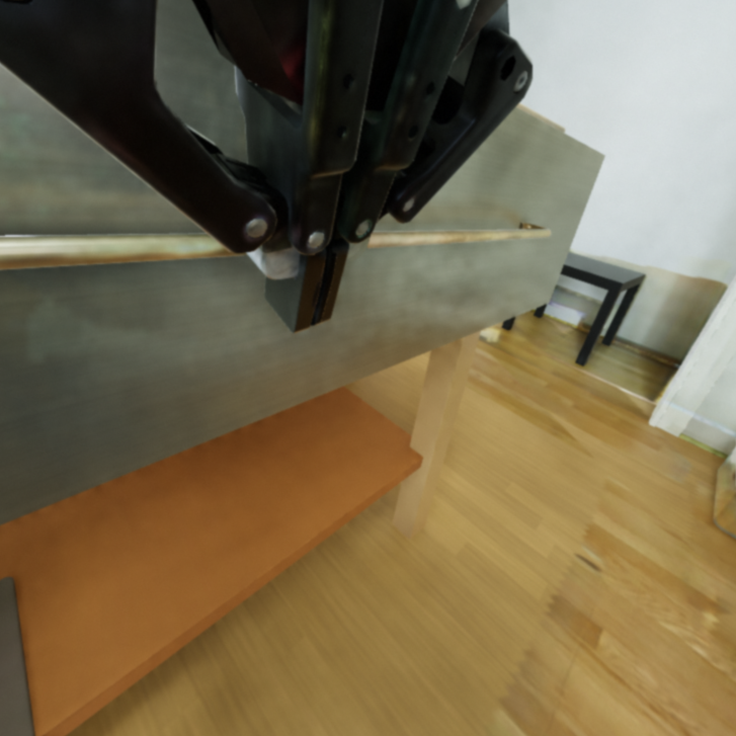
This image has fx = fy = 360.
The black side table at pixel (601, 277) — depth? In mm, please.
=> 1661 millimetres.
The surface at (587, 675) — depth? In mm, please.
=> 692 millimetres.
The surface at (274, 364) — depth? In mm, please.
=> 190 millimetres.
The surface at (440, 306) — depth? In mm, please.
=> 273 millimetres.
The surface at (731, 392) — depth? In mm, please.
=> 1225 millimetres.
